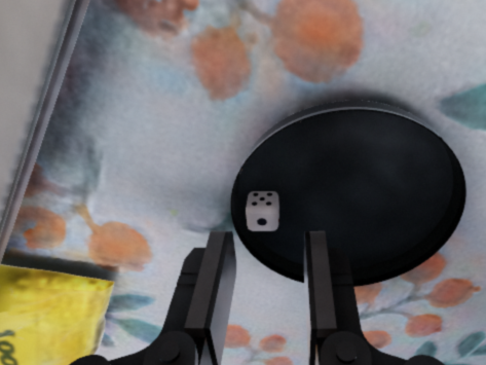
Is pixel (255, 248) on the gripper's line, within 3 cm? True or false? true
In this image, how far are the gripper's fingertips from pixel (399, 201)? roughly 5.5 cm
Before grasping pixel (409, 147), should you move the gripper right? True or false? true
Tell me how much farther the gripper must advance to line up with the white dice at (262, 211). roughly 1.6 cm
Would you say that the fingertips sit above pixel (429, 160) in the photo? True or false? false
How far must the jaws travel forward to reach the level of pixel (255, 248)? roughly 2.3 cm
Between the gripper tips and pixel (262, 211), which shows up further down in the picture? the gripper tips
